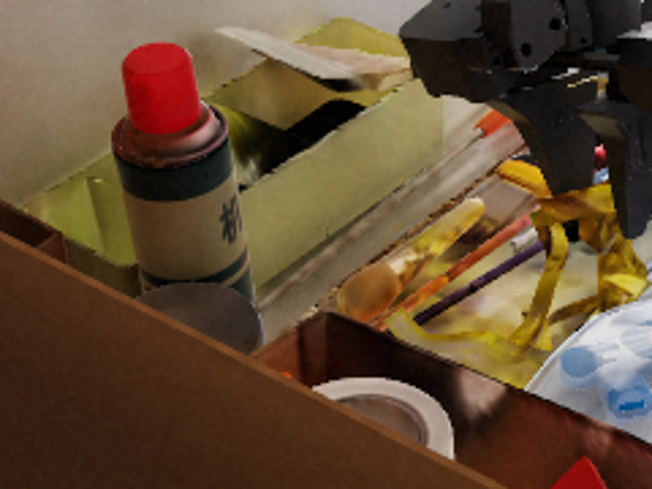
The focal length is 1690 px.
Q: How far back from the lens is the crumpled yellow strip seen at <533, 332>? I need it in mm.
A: 786 mm.
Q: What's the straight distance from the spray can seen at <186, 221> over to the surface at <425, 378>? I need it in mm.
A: 123 mm.
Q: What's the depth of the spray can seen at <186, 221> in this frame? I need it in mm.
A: 726 mm.
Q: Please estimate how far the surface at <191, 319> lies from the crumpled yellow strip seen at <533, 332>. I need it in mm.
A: 167 mm.
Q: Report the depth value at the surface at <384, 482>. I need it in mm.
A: 337 mm.
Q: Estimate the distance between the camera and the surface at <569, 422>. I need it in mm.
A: 659 mm.
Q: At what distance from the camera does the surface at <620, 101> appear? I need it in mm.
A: 709 mm.
